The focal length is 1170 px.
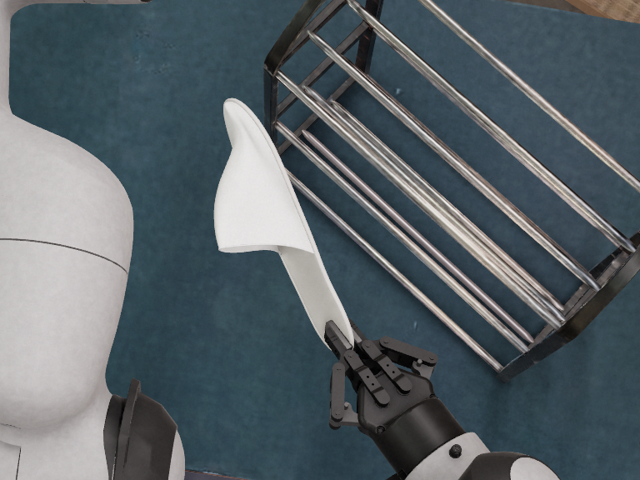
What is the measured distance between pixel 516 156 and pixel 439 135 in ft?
0.694

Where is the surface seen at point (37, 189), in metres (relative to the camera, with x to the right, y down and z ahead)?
(-0.186, -0.033, 0.771)

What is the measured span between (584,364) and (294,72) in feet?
1.817

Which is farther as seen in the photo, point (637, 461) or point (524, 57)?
point (524, 57)

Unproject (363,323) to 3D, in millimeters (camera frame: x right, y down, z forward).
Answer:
(57, 110, 1524)

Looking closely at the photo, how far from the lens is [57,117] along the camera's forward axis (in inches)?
62.14

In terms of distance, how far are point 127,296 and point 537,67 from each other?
64.2 centimetres

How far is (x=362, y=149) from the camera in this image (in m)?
1.219

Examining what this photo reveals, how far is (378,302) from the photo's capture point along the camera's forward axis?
5.023 ft

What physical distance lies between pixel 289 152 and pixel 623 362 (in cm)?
52.3

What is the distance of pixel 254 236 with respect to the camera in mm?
1095

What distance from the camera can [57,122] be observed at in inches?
62.08

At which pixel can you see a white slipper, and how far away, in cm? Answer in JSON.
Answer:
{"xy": [264, 187], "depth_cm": 109.7}

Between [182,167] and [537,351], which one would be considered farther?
[182,167]

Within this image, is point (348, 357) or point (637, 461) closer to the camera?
point (348, 357)

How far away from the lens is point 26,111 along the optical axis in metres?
1.579

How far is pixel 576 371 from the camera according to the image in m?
1.517

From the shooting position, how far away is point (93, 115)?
1.580m
